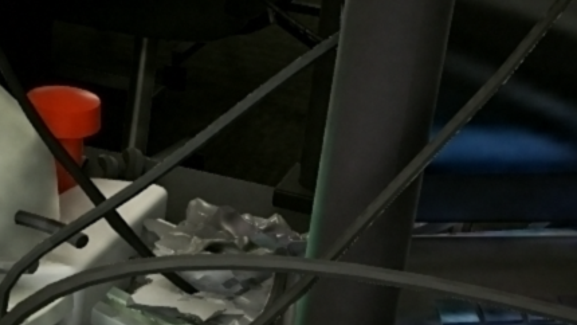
- Check whether the distance from the camera to pixel <218, 265> is below 8 in. Return a boolean.
- False
- Check whether the distance from the camera to pixel <522, 66> is below 20 in. Return a boolean.
- False
- Check whether the distance from the camera to pixel <149, 284> is below 13 in. Return a boolean.
- False
- Check whether the distance from the camera to pixel <482, 70> is below 50 in. Return a boolean.
- True
- Check whether the distance from the camera to pixel <342, 67> is below 12 in. Return a boolean.
- False
- Check whether the distance from the camera to pixel <36, 149> is below 70 in. Return a boolean.
- True
- What's the length of the vector from pixel <36, 149> to pixel <218, 265>?
- 13.9 in.
